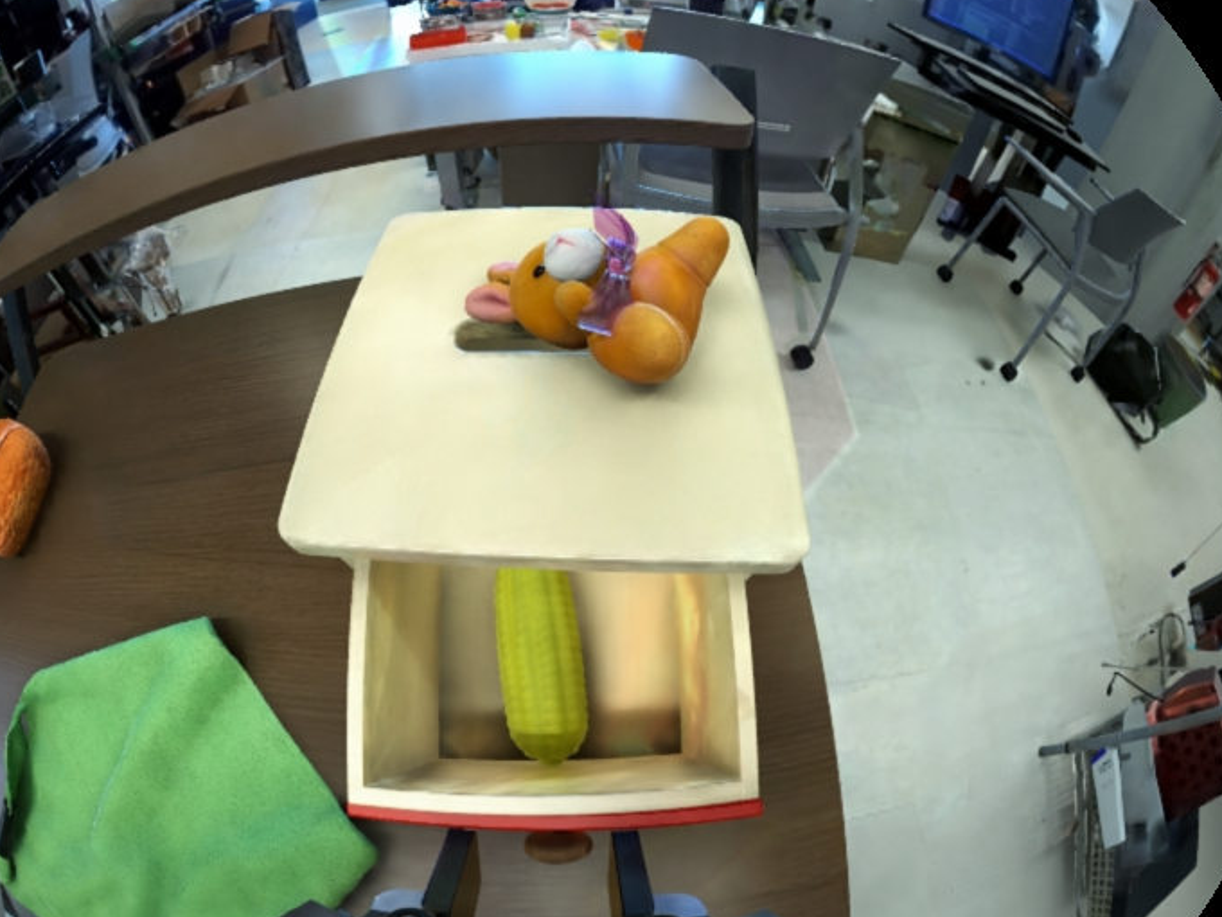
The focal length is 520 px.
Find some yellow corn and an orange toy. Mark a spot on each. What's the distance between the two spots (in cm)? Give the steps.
Yellow corn: at (545, 646), depth ≈ 18.6 cm
Orange toy: at (638, 319), depth ≈ 11.6 cm
Gap in the image plane ≈ 9.9 cm
Depth gap = 18.6 - 11.6 = 7.0 cm
Distance = sqrt(gap in the image plane^2 + depth gap^2) = sqrt(9.9^2 + 7.0^2) = 12.1 cm
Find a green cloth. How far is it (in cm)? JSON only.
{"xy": [132, 863], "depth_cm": 15.1}
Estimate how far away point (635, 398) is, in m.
0.15
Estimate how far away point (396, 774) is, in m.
0.15
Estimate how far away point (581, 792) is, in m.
0.12
